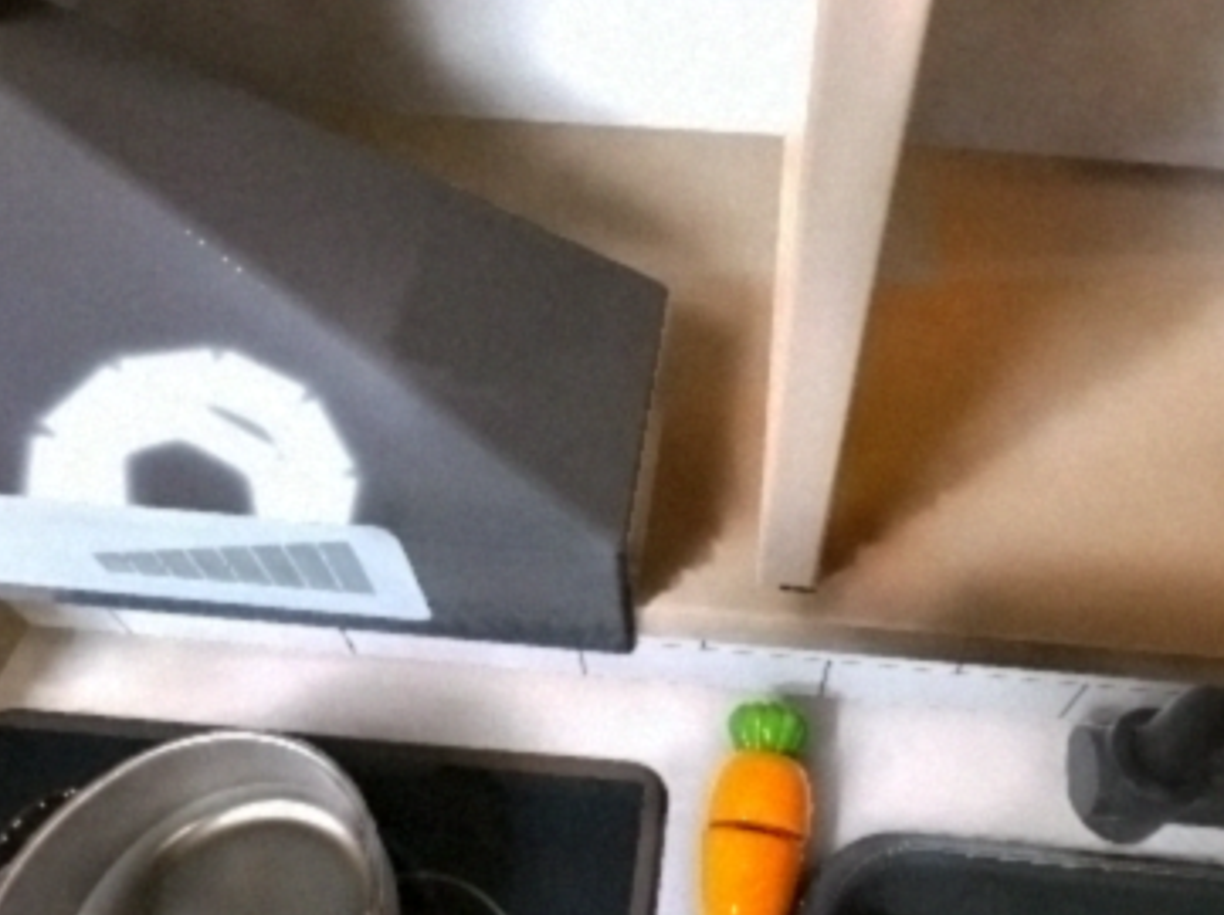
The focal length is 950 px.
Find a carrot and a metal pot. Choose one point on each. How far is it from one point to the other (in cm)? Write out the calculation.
Carrot: pixel (747, 869), depth ≈ 31.9 cm
Metal pot: pixel (140, 855), depth ≈ 34.1 cm
Offset in the image plane ≈ 21.7 cm
Depth offset = 34.1 - 31.9 = 2.2 cm
Total distance = √(offset in the image plane² + depth offset²) = √(21.7² + 2.2²) = 21.8 cm
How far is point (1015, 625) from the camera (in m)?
0.126
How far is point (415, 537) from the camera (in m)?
0.114
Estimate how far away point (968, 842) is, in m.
0.352
